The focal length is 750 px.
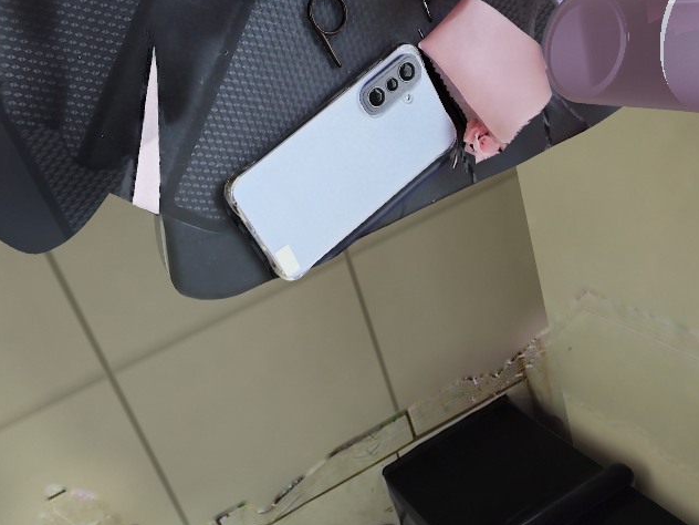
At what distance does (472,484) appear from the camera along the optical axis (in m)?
1.450

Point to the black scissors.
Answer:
(330,33)

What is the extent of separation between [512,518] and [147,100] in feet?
3.689

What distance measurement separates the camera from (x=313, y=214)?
0.532 metres

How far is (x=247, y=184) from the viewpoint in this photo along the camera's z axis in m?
0.504

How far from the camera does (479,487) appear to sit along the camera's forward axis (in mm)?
1438

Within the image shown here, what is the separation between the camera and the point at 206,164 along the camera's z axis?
500 millimetres

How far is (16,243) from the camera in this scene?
0.460 m

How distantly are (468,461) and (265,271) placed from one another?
3.568 feet

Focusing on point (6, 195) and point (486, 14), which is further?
point (486, 14)

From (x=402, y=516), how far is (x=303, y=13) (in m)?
1.271

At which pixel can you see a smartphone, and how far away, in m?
(289,186), 0.518 m

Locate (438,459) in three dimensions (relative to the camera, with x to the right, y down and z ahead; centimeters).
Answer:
(18.2, 40.2, 154.0)

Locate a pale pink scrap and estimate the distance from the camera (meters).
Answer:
(147, 156), 0.479 meters

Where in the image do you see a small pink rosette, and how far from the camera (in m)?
(473, 130), 0.558 m

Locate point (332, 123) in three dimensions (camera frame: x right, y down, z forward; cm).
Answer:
(-1.2, -9.6, 52.0)

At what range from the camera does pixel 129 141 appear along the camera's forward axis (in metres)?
0.474

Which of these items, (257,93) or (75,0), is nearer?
(75,0)

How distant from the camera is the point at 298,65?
51.0cm

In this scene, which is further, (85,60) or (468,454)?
(468,454)

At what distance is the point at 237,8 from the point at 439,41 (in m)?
0.148
